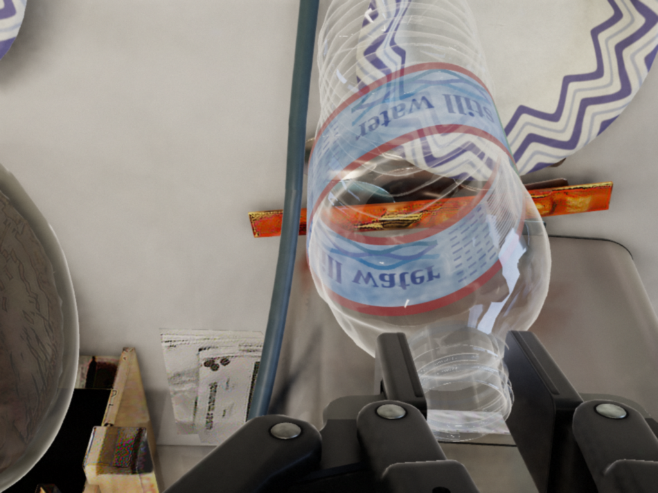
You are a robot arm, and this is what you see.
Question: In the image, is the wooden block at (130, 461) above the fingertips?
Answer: No.

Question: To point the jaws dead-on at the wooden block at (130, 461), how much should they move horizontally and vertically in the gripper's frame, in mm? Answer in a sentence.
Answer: It needs 147 mm left and 179 mm down.

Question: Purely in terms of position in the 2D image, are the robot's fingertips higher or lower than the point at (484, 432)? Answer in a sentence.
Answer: In the 2D image, the robot's fingertips appear higher than the point at (484, 432).

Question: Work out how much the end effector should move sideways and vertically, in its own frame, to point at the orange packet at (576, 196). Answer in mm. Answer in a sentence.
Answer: To line the gripper up with the orange packet at (576, 196) in its own frame, it should move 122 mm right and 14 mm down.

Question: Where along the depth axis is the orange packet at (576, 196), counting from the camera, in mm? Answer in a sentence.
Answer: The orange packet at (576, 196) sits about 433 mm away.

